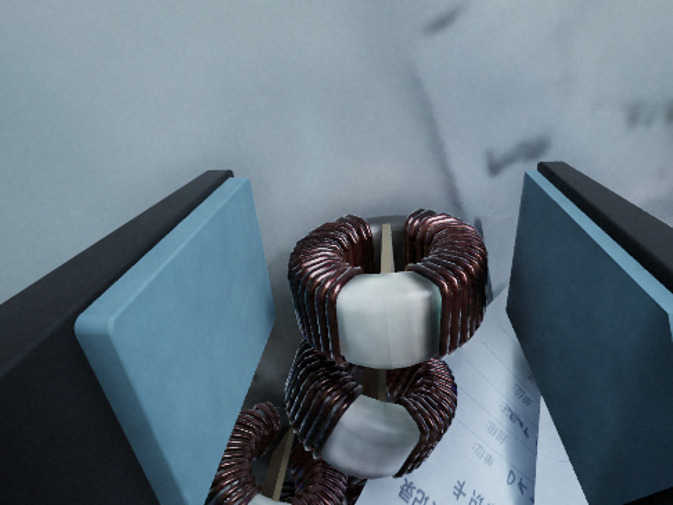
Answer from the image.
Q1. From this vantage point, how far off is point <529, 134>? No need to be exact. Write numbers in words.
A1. eight centimetres

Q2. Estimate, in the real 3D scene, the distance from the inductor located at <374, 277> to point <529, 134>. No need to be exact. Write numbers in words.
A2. five centimetres

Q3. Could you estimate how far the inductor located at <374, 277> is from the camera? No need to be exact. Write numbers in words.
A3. six centimetres

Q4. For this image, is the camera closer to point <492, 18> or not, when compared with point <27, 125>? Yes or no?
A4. yes

